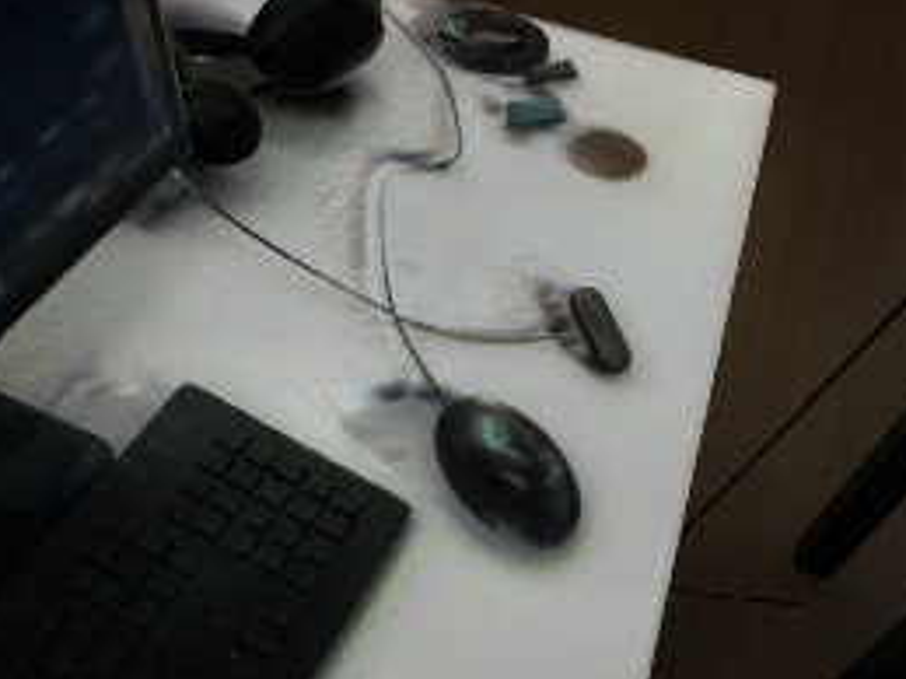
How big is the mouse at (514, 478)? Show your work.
Actual span ≈ 10.2 cm
Endpoints: (444, 408), (571, 535)
Apparent span = √((571 - 444)² + (535 - 408)²) = 180 px
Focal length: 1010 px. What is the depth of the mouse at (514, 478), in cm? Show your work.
Depth = focal length × actual span / apparent span = 1010 × 10.2 / 180 = 57.2 cm
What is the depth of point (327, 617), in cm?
51.7
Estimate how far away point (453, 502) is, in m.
0.572
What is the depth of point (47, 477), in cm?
55.3
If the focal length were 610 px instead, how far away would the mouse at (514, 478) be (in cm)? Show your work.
Depth = focal length × actual span / apparent span = 610 × 10.2 / 180 = 34.6 cm
